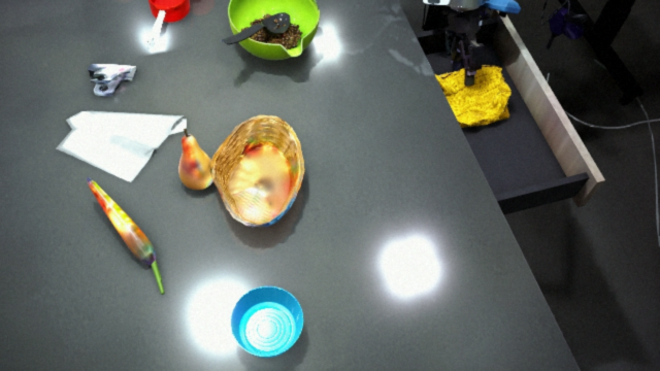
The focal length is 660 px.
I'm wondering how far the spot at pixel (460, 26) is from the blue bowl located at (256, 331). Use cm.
Close to 78cm.

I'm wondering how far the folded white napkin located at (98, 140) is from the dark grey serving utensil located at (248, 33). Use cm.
Close to 36cm.

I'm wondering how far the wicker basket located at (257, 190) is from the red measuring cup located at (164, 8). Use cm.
Close to 47cm.

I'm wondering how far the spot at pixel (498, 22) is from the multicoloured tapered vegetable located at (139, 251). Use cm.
Close to 100cm.

